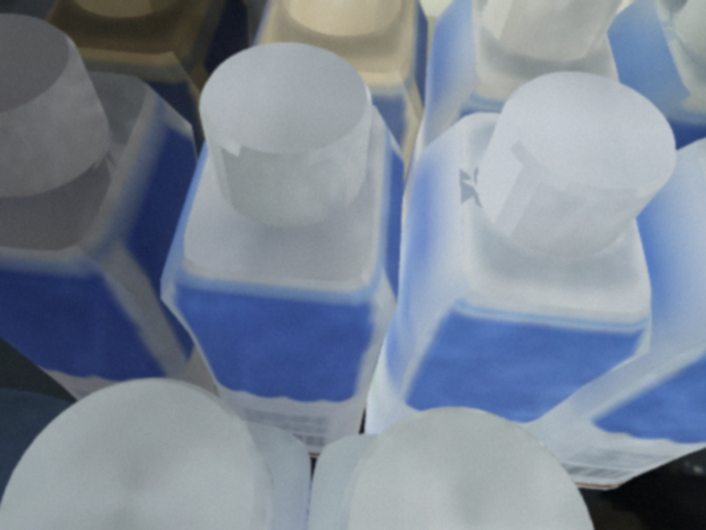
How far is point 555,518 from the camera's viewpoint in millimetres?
75

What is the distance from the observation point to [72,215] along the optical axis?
9.5 cm

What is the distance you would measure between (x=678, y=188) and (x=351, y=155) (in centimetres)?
7.5

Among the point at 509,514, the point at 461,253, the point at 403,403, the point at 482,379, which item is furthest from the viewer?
the point at 403,403

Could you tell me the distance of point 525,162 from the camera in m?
0.084

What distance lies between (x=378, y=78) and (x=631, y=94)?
53mm

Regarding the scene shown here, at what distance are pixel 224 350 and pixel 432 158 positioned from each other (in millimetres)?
63

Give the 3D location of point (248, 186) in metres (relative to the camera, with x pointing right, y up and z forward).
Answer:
(-0.017, 0.013, 0.087)

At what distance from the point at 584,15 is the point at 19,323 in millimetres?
138

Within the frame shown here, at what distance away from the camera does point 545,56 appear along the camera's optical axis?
4.84 inches

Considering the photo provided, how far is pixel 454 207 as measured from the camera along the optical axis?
0.104 meters

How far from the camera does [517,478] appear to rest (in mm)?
78

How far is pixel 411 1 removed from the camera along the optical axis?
13.8cm

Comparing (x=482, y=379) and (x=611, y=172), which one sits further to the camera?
(x=482, y=379)

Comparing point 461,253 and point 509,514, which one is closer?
point 509,514

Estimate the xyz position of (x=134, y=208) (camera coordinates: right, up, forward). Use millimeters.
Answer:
(-43, 11, 105)

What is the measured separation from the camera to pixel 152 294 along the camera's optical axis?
111mm
